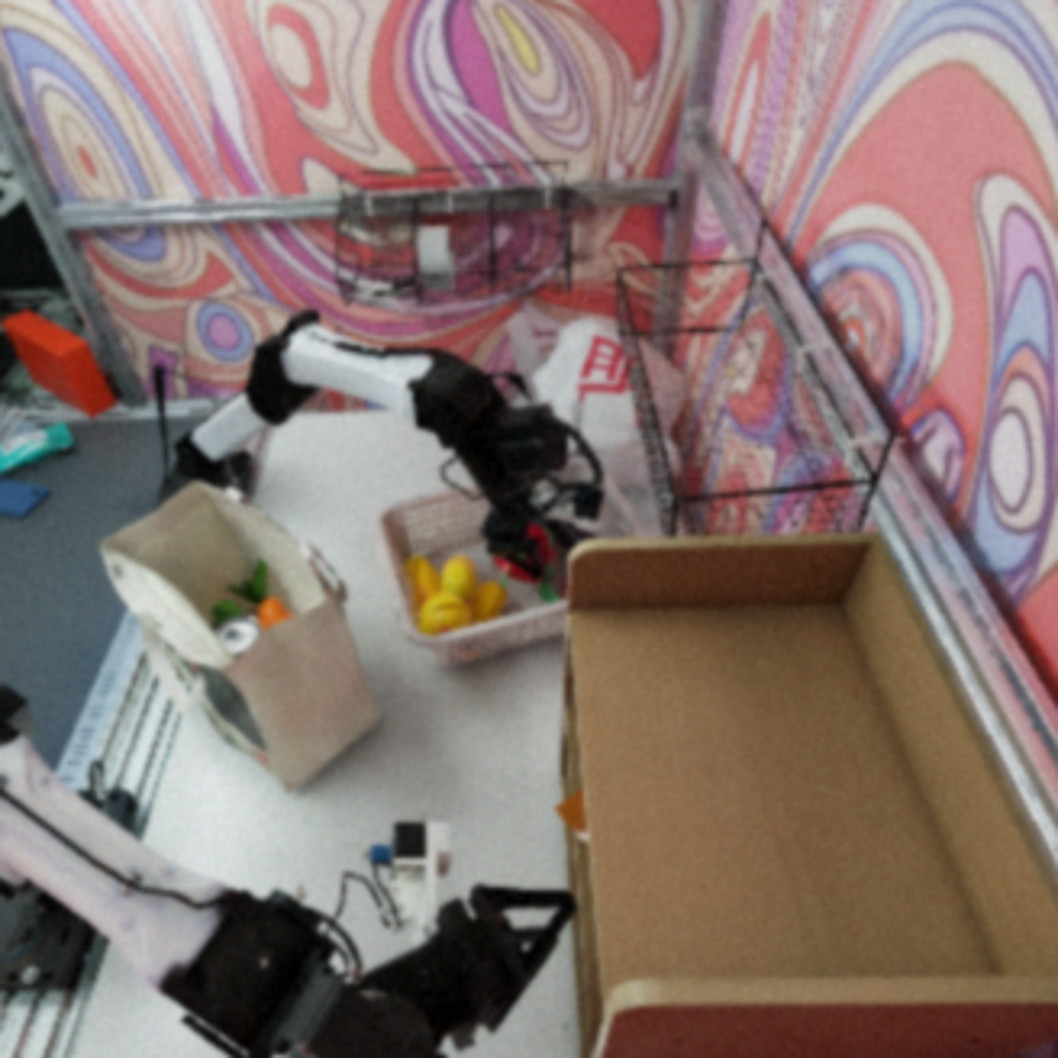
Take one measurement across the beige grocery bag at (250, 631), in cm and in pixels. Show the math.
Real size: about 35.4 cm
Edge pixels: (166, 503), (332, 757)
Size in the image = sqrt((332 - 166)^2 + (757 - 503)^2) = 303 px
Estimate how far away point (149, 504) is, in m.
1.250
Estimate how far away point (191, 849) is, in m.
0.830
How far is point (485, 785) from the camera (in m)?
0.869
